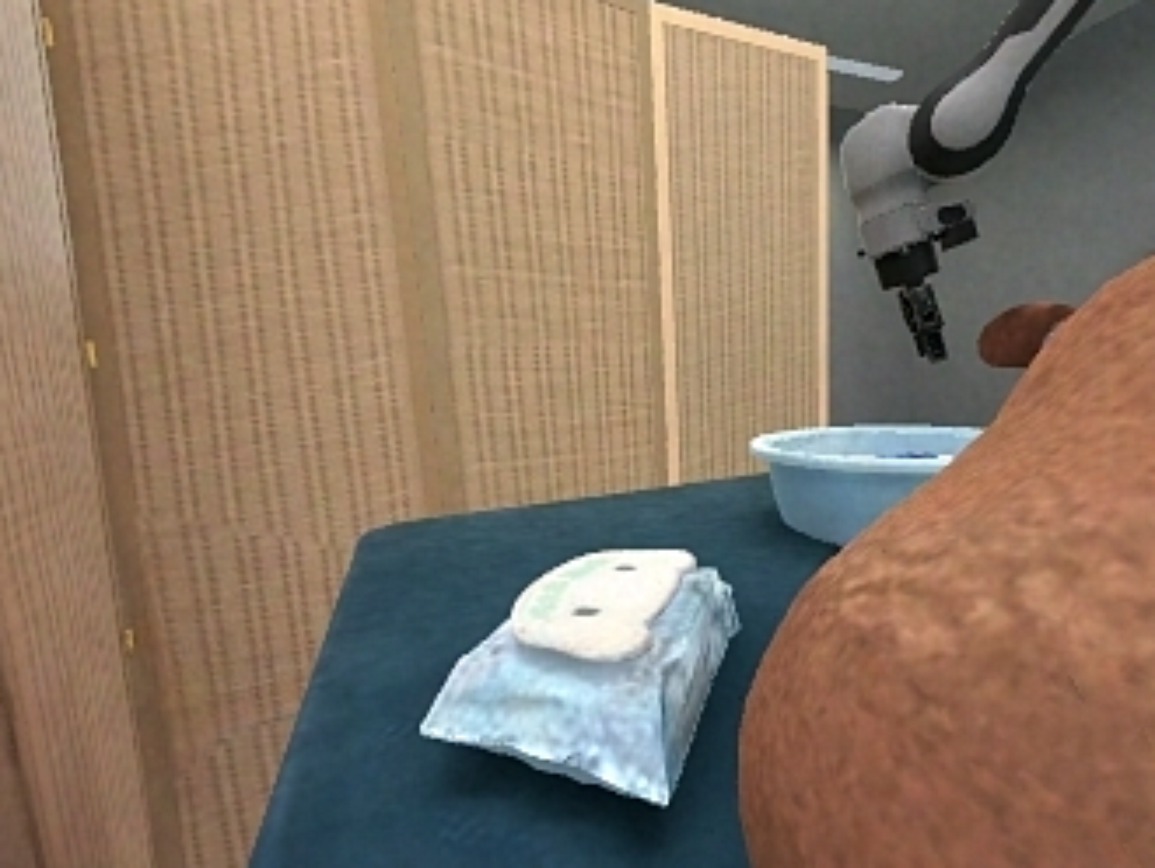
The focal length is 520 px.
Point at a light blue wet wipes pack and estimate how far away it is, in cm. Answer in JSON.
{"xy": [593, 649], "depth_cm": 21.3}
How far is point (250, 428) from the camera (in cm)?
85.4
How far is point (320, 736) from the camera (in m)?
0.25
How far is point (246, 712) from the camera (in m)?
0.89
